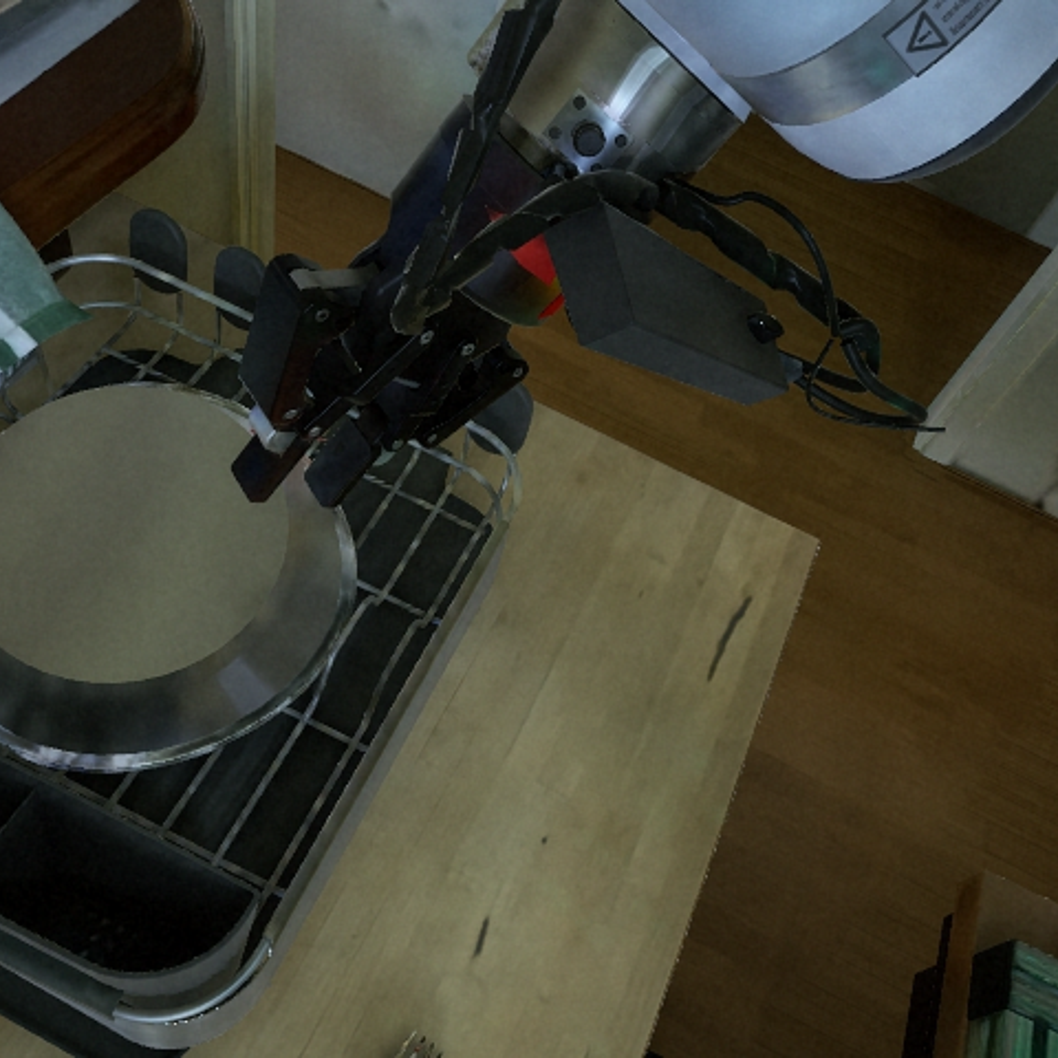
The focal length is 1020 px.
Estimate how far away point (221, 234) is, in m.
1.193
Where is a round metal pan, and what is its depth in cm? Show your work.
Position in the image: (122, 629)
Edge pixels: (26, 416), (227, 742)
Span in the image = sqrt((227 - 26)**2 + (742 - 416)**2) = 383 px
Actual span ~ 19.8 cm
Distance = focal length * actual span / span in the image = 1020 * 19.8 / 383 = 52.7 cm
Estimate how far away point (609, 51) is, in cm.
31.2
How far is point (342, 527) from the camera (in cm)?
59.6
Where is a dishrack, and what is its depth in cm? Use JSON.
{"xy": [243, 992], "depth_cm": 42.5}
